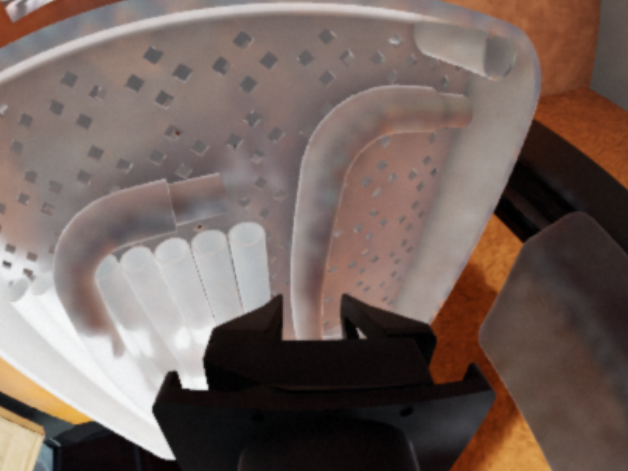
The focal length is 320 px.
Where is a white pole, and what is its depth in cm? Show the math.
Location: (252, 269)
Edge pixels: (234, 269), (267, 263)
Apparent size = √((267 − 234)² + (269 − 263)²) = 34 px
True size ≈ 1.7 cm
Distance from the camera = focal length × true size / apparent size = 320 × 1.7 / 34 = 16.0 cm
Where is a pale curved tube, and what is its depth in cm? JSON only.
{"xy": [348, 132], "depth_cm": 11.4}
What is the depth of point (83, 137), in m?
0.097
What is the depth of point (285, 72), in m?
0.107
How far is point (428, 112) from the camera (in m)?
0.115
